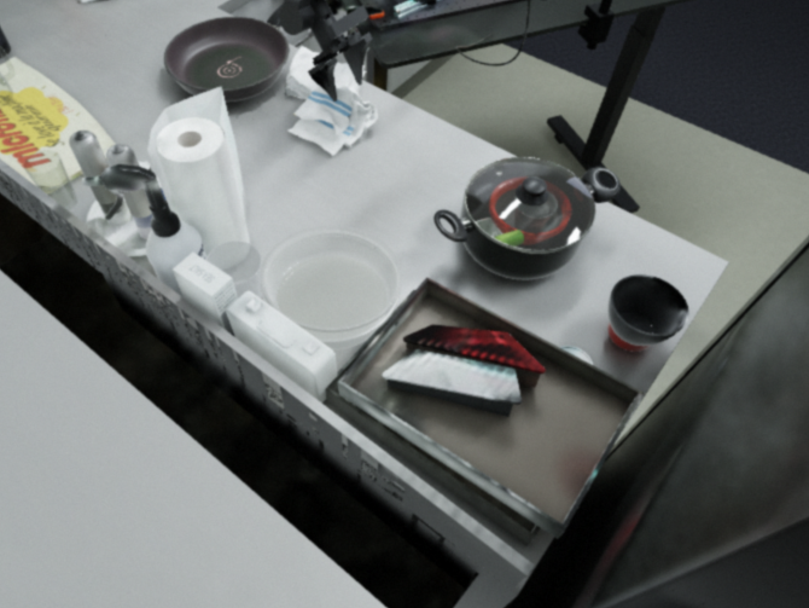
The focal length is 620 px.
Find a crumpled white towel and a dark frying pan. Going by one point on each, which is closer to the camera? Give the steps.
Crumpled white towel: pixel (335, 120), depth ≈ 144.2 cm
Dark frying pan: pixel (204, 59), depth ≈ 161.3 cm
Depths: 144.2 < 161.3
Answer: crumpled white towel
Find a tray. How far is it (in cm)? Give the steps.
Position in the image: (545, 449)
Opposite edges: (386, 325), (601, 466)
Size in the image = √((601 - 386)² + (466 - 325)²) = 257 px
Real size ≈ 41.0 cm
Distance from the camera = focal length · real size / size in the image = 620 · 41.0 / 257 = 98.9 cm
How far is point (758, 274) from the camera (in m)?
2.37
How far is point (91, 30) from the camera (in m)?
1.71
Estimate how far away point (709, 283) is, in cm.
120.4
